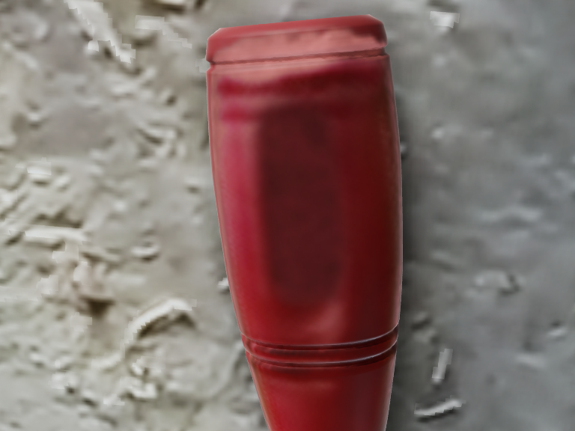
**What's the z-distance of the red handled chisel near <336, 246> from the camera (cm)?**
12.0

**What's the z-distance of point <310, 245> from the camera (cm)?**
12.0

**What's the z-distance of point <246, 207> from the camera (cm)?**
12.0

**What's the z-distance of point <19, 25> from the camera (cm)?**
13.8

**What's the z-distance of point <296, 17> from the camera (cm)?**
13.5

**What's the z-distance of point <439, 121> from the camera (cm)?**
13.9

